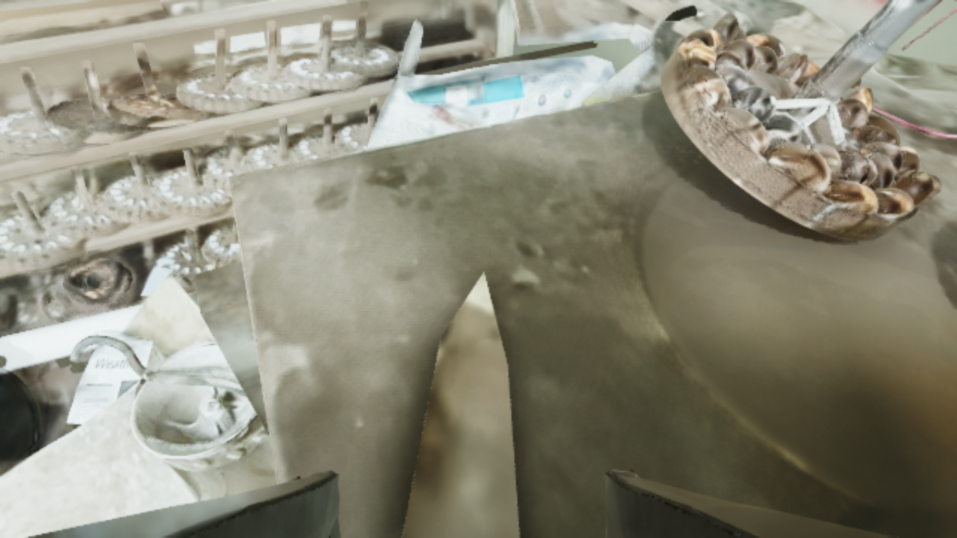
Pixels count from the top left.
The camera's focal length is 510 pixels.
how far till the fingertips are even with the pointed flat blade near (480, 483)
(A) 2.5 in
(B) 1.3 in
(A) 2.5 in
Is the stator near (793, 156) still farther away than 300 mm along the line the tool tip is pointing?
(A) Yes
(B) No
(B) No
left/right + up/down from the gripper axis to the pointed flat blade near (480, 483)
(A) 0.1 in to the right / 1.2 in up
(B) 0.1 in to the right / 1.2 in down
(B) 0.1 in to the right / 1.2 in down
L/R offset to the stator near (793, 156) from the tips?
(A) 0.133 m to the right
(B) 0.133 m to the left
(A) 0.133 m to the right
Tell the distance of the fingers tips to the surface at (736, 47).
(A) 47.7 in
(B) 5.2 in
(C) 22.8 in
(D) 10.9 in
(D) 10.9 in
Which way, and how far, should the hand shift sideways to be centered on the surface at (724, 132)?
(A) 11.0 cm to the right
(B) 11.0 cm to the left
(A) 11.0 cm to the right
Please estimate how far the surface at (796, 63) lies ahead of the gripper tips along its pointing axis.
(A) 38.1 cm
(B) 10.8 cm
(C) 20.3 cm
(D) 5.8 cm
(C) 20.3 cm
